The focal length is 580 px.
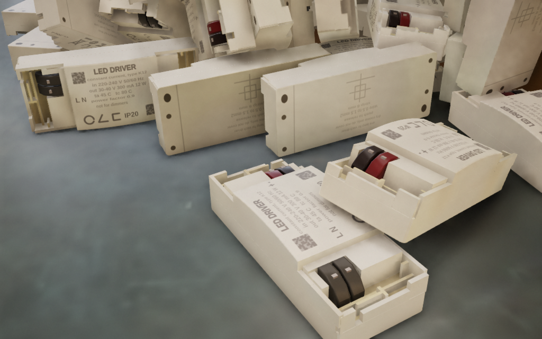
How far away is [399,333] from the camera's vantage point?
190mm

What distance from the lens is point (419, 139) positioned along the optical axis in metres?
0.217

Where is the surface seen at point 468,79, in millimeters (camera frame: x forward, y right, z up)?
(297, 101, 46)

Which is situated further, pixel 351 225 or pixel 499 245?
pixel 499 245

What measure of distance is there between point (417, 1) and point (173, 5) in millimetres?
140

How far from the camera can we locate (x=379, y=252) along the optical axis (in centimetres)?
19.5

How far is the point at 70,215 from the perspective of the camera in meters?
0.248

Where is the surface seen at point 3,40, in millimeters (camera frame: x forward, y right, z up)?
(433, -198, 96)

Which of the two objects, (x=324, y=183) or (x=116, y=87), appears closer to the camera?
(x=324, y=183)

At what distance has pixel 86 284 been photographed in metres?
0.213

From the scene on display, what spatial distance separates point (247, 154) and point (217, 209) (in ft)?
0.172

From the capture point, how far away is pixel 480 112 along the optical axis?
284mm

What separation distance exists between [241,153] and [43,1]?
13.1cm

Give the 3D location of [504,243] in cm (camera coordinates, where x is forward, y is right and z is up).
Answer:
(22.8, 9.1, -2.9)

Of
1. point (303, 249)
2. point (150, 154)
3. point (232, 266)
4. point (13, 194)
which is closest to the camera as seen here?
point (303, 249)

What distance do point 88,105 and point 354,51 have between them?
0.461ft

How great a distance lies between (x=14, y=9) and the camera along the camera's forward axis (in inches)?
15.96

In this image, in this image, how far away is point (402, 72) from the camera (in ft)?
0.960

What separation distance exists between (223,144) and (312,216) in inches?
4.06

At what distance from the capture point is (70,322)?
19.8 centimetres

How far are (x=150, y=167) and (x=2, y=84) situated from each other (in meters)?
0.149

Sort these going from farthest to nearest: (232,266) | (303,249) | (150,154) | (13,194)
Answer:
(150,154), (13,194), (232,266), (303,249)

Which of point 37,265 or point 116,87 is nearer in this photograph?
point 37,265
